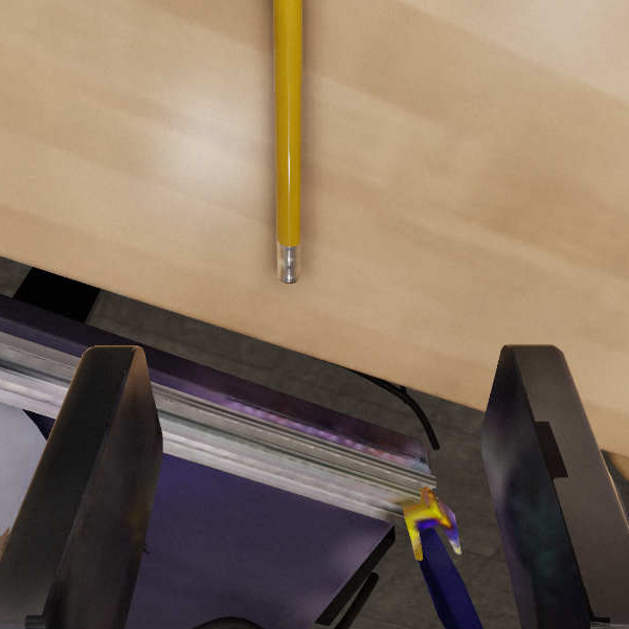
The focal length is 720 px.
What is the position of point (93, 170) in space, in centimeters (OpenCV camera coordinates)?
(-6.9, -4.5, 22.5)

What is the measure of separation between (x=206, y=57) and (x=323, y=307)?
93 millimetres

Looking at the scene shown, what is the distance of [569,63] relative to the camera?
20.1 centimetres

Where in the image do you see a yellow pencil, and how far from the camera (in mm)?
[286, 50], 193 mm

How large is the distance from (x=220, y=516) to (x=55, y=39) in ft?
1.097

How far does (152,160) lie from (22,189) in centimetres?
4.4

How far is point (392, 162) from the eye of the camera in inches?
8.68

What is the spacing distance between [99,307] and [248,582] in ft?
3.450

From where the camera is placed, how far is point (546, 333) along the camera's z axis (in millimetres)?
258

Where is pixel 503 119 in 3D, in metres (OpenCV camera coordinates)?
(0.056, -0.057, 0.211)

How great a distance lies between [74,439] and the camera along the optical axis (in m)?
0.075

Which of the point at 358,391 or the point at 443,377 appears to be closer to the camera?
the point at 443,377

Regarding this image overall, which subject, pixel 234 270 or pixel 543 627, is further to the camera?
pixel 234 270

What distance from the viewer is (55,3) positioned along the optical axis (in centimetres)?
19.5

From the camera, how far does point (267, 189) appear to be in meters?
0.227

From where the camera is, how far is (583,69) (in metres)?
0.202

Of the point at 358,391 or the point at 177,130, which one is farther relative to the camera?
the point at 358,391

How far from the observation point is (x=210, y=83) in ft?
0.680
